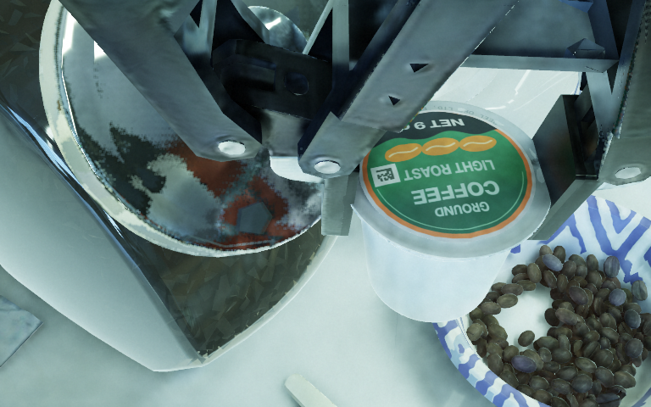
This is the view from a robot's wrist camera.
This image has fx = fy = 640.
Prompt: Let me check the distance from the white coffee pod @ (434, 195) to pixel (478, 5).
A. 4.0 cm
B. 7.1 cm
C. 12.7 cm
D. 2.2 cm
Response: B

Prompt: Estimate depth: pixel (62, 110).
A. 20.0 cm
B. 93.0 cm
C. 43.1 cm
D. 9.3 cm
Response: A

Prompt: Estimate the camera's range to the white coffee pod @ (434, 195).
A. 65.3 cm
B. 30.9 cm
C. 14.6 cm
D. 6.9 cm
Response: C

